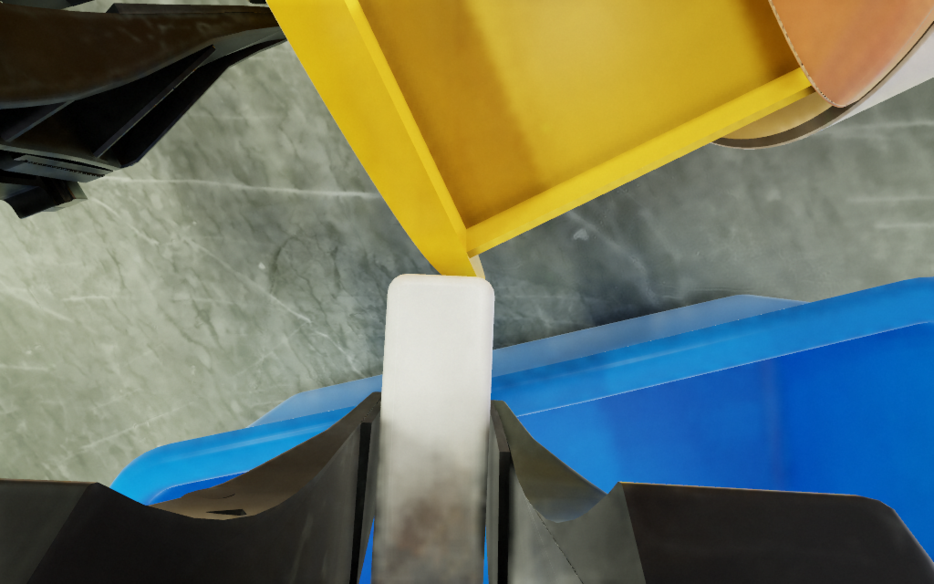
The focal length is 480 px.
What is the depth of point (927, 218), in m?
0.307
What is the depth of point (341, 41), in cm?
12.0
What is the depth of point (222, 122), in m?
0.293
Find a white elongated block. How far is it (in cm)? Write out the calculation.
Location: (453, 391)
Edges: (379, 428), (488, 433)
Apparent size = sqrt((488 - 379)**2 + (433 - 428)**2) = 109 px
Physical size ~ 2.7 cm
Distance = focal length * physical size / apparent size = 480 * 2.7 / 109 = 11.9 cm
